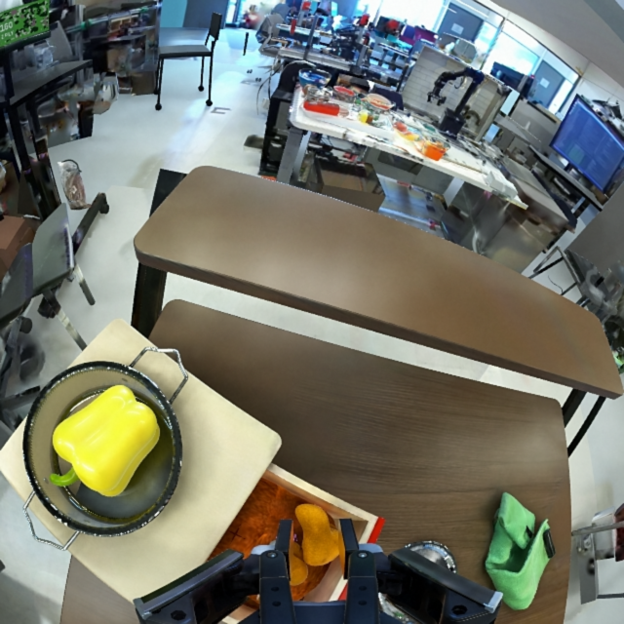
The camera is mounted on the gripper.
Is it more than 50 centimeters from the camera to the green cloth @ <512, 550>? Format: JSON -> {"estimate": false}
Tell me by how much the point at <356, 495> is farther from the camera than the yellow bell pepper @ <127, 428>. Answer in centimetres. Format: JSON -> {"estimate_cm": 14.5}
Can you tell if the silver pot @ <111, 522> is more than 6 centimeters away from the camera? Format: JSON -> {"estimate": true}
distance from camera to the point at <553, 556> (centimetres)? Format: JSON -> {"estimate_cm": 24.3}
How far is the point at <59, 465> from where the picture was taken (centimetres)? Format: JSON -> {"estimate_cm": 13.5}
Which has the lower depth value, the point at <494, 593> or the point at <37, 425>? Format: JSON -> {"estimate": "point at <494, 593>"}
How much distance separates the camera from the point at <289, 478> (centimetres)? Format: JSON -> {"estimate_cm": 18.7}
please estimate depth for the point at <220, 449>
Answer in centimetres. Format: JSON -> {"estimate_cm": 17.6}
